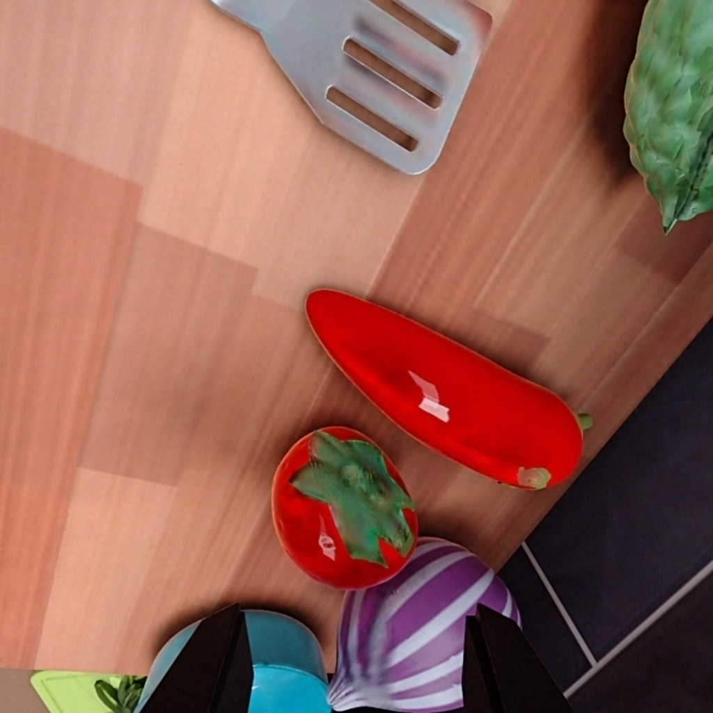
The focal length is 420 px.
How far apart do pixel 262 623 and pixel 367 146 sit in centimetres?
16.6

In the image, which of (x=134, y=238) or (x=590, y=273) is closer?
(x=134, y=238)

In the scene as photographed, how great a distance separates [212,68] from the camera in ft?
0.280

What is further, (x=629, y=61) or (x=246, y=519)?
(x=246, y=519)

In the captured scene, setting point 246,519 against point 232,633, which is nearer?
point 232,633

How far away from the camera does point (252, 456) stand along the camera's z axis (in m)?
0.133

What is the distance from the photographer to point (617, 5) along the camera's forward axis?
0.091 metres

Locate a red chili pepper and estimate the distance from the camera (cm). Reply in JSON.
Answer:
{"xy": [493, 405], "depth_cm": 10.5}

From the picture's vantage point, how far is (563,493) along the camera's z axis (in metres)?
0.166

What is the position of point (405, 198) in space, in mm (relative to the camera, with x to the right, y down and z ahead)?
(12, -39, 103)

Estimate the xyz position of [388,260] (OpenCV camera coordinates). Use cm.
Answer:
(0.8, -2.5, 11.0)

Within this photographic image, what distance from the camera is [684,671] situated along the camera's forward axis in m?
0.115

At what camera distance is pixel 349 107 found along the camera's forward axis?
0.092 m

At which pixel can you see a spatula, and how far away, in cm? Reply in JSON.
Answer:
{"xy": [285, 33], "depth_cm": 8.1}

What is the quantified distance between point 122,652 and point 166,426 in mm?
116

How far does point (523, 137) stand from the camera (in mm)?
101

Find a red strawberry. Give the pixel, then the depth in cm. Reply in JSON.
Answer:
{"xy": [336, 477], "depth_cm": 10.4}

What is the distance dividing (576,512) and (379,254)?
0.412 ft

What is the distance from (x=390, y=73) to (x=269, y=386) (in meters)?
0.084

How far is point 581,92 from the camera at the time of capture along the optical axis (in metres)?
0.098
